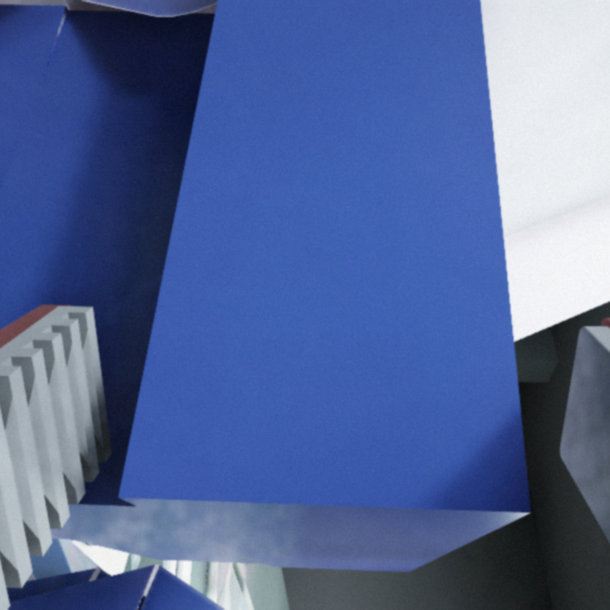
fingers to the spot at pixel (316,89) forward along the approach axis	2.5 cm
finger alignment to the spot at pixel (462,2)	right 1.9 cm, then up 4.8 cm
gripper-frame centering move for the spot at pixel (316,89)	left 0.3 cm, then up 3.5 cm
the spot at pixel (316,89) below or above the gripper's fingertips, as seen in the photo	above
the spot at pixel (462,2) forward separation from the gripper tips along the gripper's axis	3.9 cm
